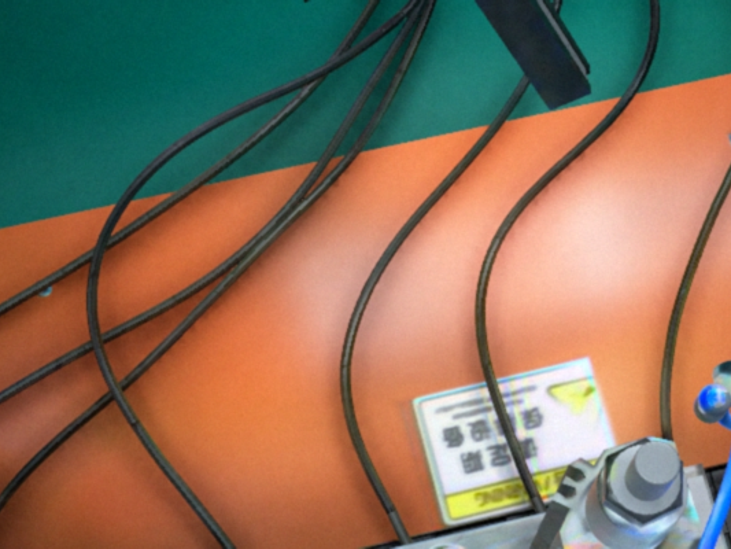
Prompt: What distance is the black cable at (280, 229) from the camera at? Tell me briefly.
Response: Maybe 0.75 m.

Prompt: Looking at this photo, what's the depth of pixel (466, 207)? Tell me briefly.
Response: Roughly 0.77 m.

Prompt: Between pixel (466, 207) and the black cable at (280, 229), how far is it? Tell me briefly.
Response: Roughly 0.07 m in a straight line.

